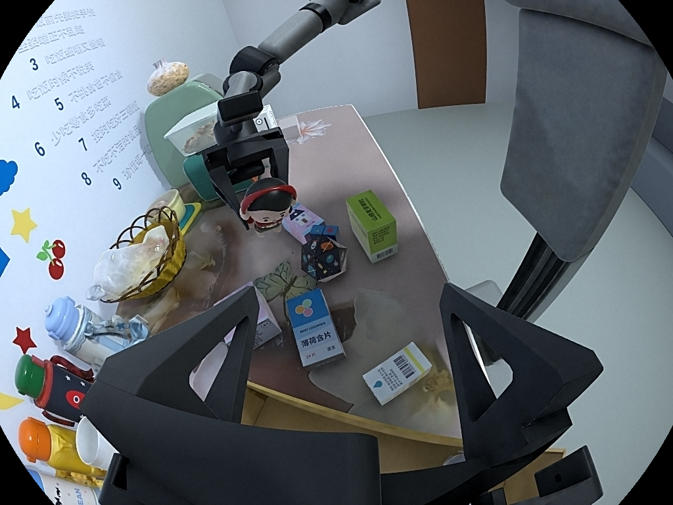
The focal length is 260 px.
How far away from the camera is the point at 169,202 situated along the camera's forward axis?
0.528 m

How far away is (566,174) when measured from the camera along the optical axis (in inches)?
7.75

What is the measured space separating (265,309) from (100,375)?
290 millimetres

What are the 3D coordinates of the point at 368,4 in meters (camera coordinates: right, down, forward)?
(0.060, -0.469, 0.332)

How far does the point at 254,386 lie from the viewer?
200 mm

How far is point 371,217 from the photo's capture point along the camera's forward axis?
1.147 feet

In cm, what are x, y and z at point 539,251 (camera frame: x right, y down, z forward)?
(41.5, -0.2, 42.0)

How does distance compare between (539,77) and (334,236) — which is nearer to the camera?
(539,77)

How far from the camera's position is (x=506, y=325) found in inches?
2.57

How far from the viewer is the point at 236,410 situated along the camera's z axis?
0.087m

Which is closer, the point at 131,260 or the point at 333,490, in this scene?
the point at 333,490

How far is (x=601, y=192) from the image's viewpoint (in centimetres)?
15.8

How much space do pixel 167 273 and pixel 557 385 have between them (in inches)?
20.98

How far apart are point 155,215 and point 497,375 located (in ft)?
3.587

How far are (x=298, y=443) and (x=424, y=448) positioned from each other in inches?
10.60

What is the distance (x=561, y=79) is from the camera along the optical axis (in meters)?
0.147

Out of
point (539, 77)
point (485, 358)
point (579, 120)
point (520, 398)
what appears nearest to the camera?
point (520, 398)
